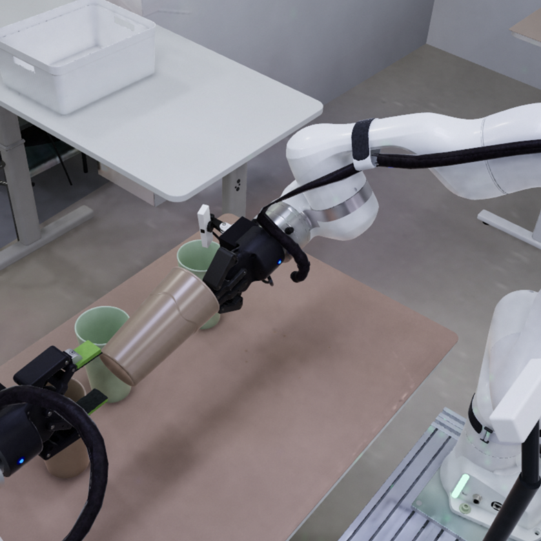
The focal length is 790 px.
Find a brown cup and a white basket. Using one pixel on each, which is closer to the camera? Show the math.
Brown cup: pixel (183, 297), depth ≈ 108.1 cm
White basket: pixel (42, 50), depth ≈ 214.2 cm
Compare the depths: 108.1 < 214.2
Closer to the camera: brown cup
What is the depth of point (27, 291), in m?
2.797
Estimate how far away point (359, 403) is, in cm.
142.9
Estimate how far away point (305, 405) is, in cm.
141.2
